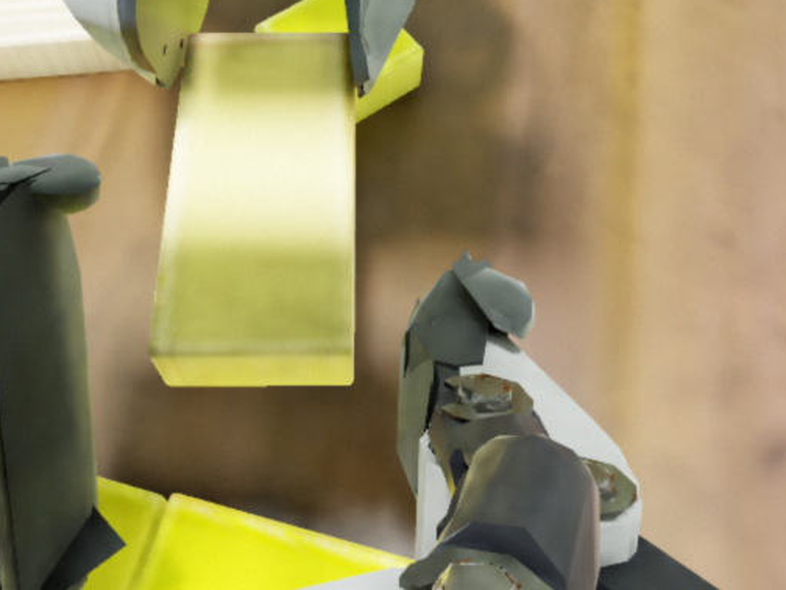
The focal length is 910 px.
The width of the pale yellow block near [242, 174] is 0.029 m.
The estimate for the length of the pale yellow block near [242, 174] is 0.061 m.
